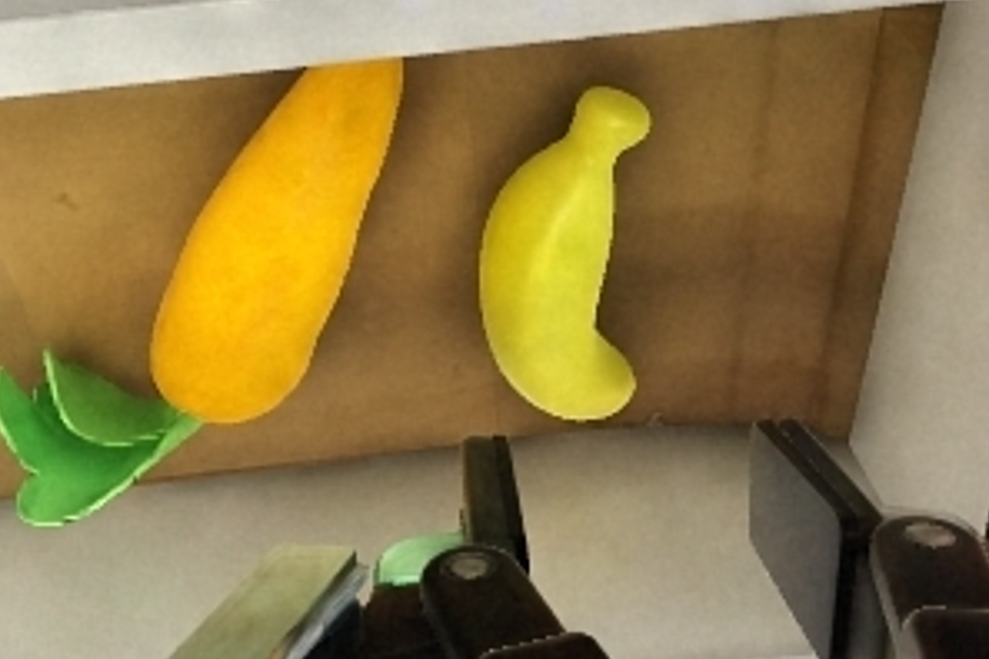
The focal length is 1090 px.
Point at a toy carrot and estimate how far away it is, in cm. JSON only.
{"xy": [231, 281], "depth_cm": 23.5}
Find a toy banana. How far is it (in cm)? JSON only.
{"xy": [534, 208], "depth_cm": 24.3}
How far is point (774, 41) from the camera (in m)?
0.242
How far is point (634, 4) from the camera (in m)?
0.168
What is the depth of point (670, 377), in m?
0.313
